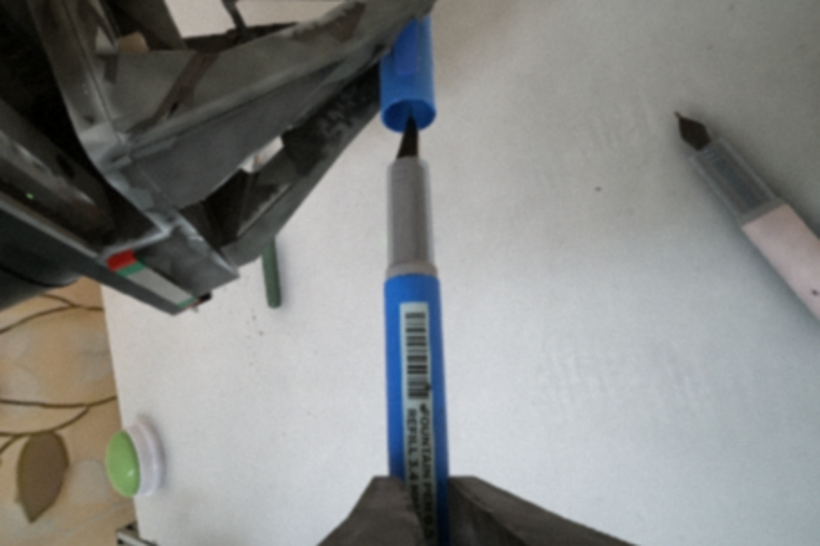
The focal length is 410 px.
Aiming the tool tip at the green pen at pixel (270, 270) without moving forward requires 3.0in to the left and 1.0in up.
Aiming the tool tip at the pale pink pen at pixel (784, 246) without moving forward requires 4.7in to the right and 1.9in up.
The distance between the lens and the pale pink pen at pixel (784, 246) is 5.0in.
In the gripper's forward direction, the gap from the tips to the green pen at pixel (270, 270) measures 9.0in.
